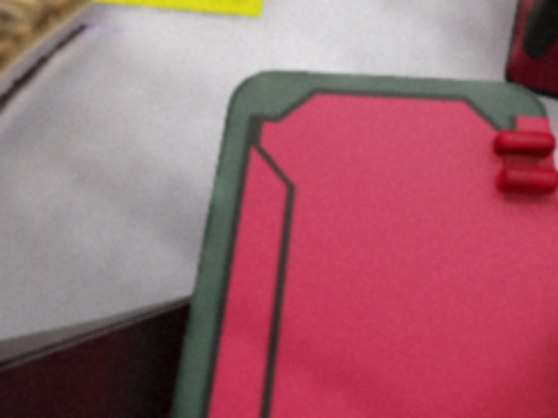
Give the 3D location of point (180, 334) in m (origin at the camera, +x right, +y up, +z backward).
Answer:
(-0.016, -0.023, -0.101)

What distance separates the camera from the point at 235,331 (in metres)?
0.09

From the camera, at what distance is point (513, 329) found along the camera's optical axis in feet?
0.27

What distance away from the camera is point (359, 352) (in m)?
0.09

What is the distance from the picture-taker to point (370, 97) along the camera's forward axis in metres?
0.10

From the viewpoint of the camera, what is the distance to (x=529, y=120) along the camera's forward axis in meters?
0.09

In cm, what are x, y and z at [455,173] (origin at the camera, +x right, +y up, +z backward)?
(3.8, 0.8, -9.1)

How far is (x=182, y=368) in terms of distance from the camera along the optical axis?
91 millimetres

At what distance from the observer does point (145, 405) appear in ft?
0.30

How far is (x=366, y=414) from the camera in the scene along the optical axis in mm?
83

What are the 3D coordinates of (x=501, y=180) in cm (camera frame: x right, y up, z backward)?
(4.5, 0.6, -8.5)

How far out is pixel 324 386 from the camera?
0.280 feet

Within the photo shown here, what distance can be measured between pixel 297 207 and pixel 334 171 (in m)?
0.01
